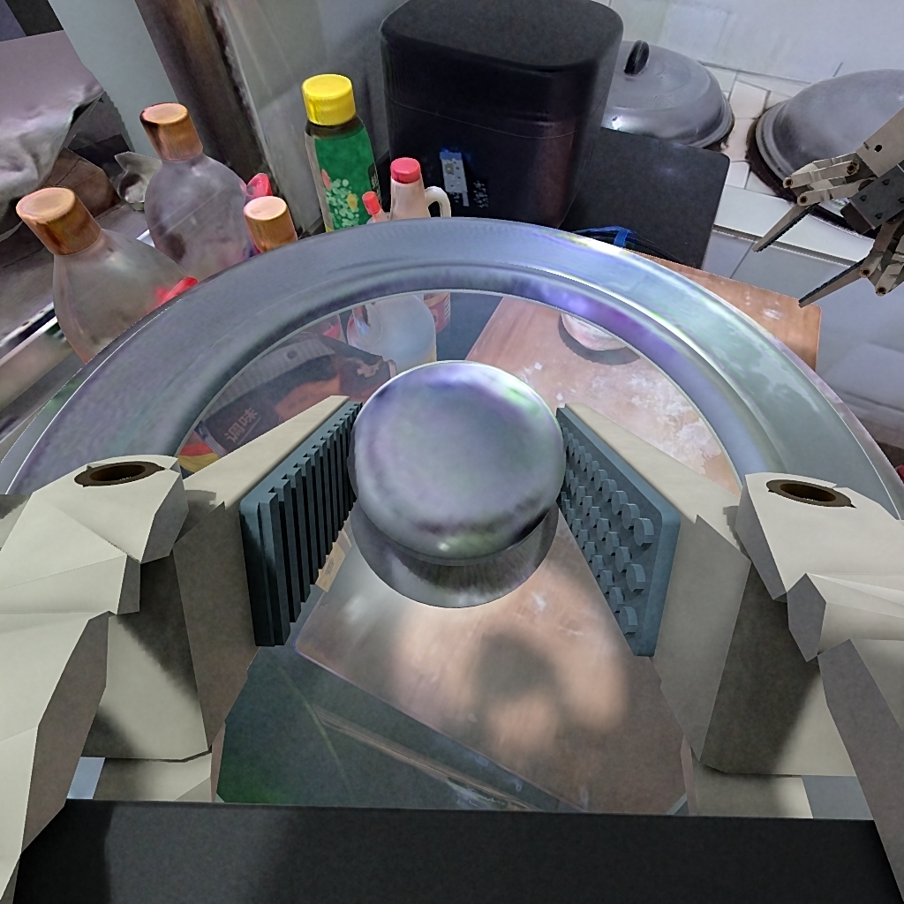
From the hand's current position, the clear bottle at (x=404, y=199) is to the left.
